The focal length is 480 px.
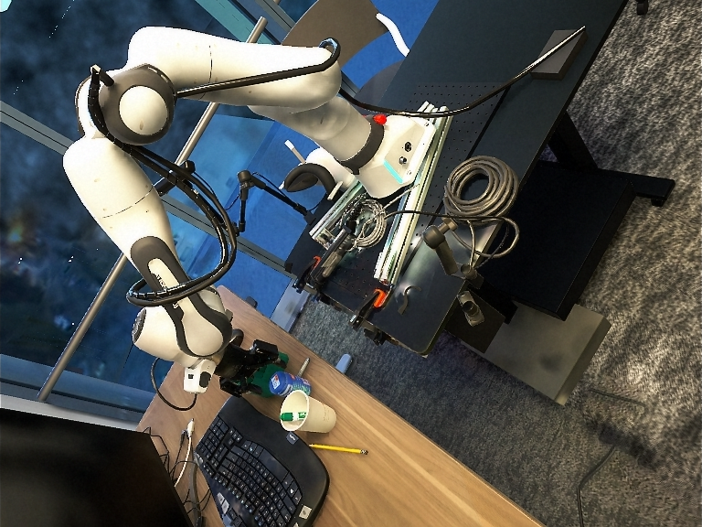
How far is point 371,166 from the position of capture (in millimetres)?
1081

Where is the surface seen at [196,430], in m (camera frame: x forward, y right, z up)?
(1.448, -0.468, -0.504)

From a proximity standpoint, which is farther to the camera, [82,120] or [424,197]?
[424,197]

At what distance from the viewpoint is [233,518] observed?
3.660 ft

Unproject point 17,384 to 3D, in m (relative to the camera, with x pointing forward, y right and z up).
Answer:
(1.946, -1.352, -0.491)

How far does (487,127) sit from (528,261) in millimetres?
636

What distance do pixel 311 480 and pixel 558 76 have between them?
3.373 ft

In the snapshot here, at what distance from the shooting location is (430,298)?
40.25 inches

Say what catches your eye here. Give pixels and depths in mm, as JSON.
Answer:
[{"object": "white paper cup", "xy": [296, 402], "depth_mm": 1108}]

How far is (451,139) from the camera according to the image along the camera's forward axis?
1.167m

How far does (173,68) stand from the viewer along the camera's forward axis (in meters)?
0.763

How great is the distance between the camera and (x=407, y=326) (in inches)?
40.61

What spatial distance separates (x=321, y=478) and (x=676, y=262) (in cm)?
123.8

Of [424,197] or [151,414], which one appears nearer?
[424,197]

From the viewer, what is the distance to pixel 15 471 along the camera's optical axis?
1.002 m

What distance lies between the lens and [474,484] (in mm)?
848

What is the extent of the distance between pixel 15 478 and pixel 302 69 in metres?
0.995

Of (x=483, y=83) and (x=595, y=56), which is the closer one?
(x=595, y=56)
